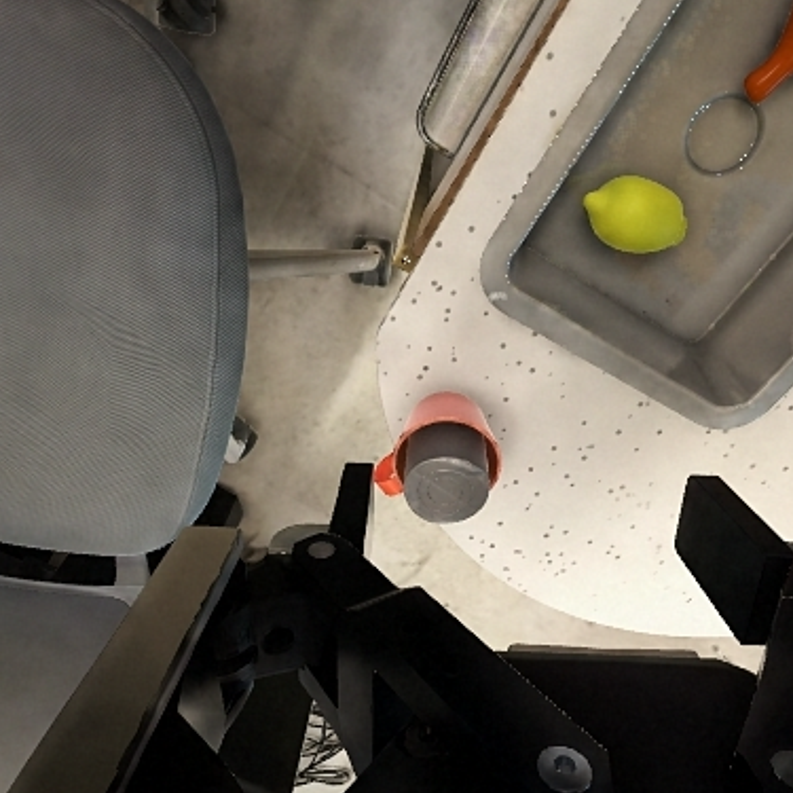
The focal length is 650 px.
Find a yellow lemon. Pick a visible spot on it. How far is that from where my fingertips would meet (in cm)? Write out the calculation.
Where the fingertips would meet: at (523, 480), depth: about 16.9 cm
Yellow lemon: at (637, 201), depth: about 33.5 cm
Forward = object depth - fingertip depth = 33.5 - 16.9 = 16.6 cm
Right of the fingertips: about 8.9 cm
Down from the fingertips: about -13.0 cm
Total distance = sqrt(forward^2 + right^2 + down^2) = sqrt(16.6^2 + 8.9^2 + (-13.0)^2) = 22.9 cm
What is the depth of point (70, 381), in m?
0.496
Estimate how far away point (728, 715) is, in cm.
8.4
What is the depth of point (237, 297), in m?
0.474
